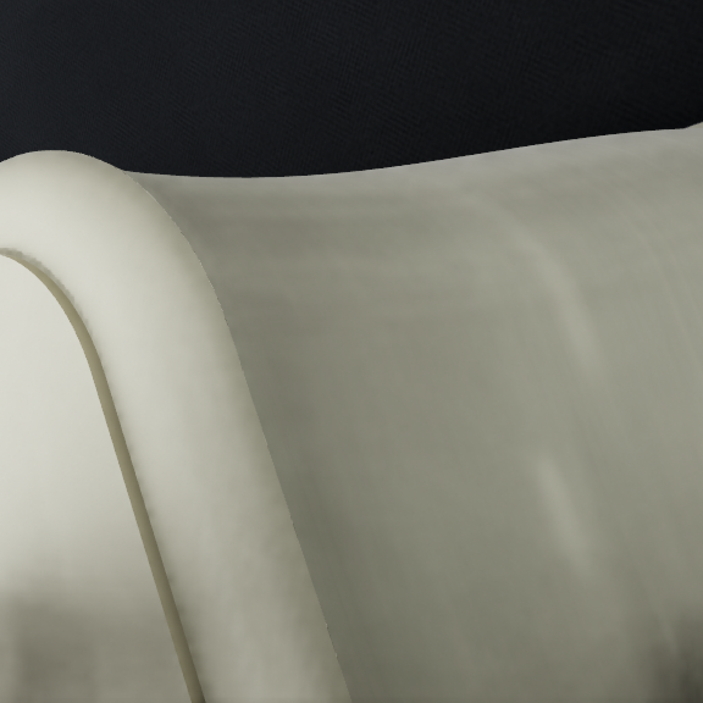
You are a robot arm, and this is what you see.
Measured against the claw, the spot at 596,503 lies right.
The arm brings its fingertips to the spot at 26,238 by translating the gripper 3 cm left, 5 cm up and 1 cm forward.
